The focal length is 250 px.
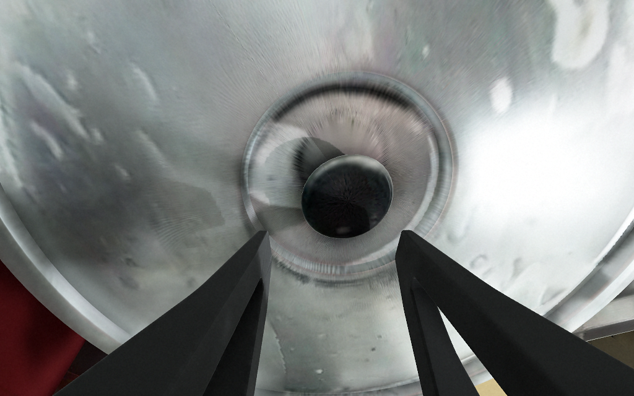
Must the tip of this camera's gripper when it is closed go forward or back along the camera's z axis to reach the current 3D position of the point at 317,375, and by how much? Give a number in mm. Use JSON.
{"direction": "forward", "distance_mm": 65}

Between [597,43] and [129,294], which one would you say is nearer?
[597,43]

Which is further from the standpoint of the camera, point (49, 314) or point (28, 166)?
point (49, 314)

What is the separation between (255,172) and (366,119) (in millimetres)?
48

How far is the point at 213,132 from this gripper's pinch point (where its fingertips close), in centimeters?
5.8

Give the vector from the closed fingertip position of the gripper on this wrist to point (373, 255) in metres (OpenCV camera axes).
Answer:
(0.020, 0.011, 0.030)

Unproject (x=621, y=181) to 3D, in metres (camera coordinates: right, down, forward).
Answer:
(0.133, -0.007, 0.110)

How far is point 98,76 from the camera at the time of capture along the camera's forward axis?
0.087m

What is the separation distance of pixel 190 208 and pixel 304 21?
0.260 feet

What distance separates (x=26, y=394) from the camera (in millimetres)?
134

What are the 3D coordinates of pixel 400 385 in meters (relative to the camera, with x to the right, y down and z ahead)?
(0.053, 0.119, 0.160)

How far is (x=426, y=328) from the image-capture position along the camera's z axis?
70 millimetres

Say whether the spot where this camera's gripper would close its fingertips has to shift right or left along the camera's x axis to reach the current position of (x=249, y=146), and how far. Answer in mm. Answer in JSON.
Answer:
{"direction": "left", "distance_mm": 31}

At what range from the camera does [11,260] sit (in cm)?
11.2

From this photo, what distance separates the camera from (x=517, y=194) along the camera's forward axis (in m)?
0.105

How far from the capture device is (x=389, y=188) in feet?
0.292

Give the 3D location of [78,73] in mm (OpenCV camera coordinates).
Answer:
(-82, -43, 87)

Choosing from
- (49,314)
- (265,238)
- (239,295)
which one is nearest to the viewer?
(239,295)

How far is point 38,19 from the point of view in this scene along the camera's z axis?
8.2 cm

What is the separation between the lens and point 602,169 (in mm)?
106

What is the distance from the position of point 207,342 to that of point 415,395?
0.561 feet

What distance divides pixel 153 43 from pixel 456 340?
195mm

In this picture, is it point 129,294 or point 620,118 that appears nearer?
point 620,118

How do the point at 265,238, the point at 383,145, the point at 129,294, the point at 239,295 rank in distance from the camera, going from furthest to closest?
1. the point at 129,294
2. the point at 383,145
3. the point at 265,238
4. the point at 239,295

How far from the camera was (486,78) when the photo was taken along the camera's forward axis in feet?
0.287

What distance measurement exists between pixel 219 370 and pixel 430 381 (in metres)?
0.054

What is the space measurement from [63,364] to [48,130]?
0.154 metres
